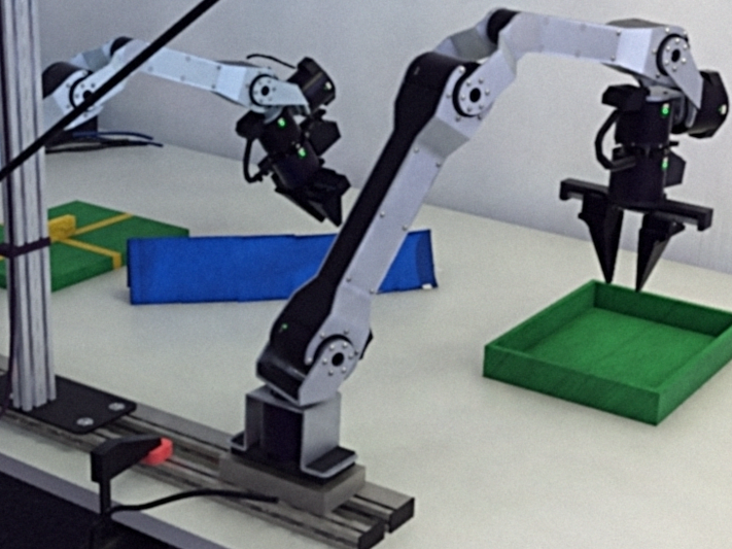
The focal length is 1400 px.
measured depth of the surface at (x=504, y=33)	1.26 meters.
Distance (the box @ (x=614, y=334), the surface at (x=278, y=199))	0.70 meters.
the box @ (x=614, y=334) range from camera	1.72 meters.
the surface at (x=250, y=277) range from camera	1.79 meters.
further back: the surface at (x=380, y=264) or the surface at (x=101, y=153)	The surface at (x=101, y=153).
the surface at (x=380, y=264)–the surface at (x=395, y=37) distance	1.00 meters.
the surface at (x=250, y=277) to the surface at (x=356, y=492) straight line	0.56 meters.
